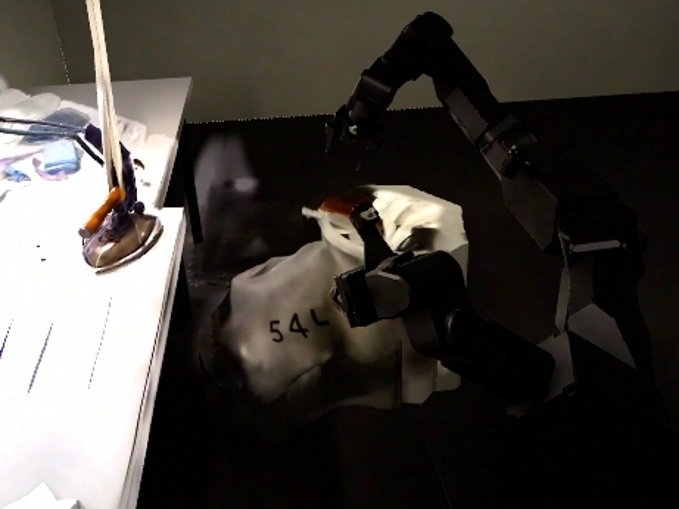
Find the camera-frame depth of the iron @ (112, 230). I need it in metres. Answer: 1.58 metres
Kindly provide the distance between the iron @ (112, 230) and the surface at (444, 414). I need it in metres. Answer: 0.94 metres
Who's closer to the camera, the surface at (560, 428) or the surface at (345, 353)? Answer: the surface at (560, 428)
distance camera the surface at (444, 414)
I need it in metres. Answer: 1.83 metres
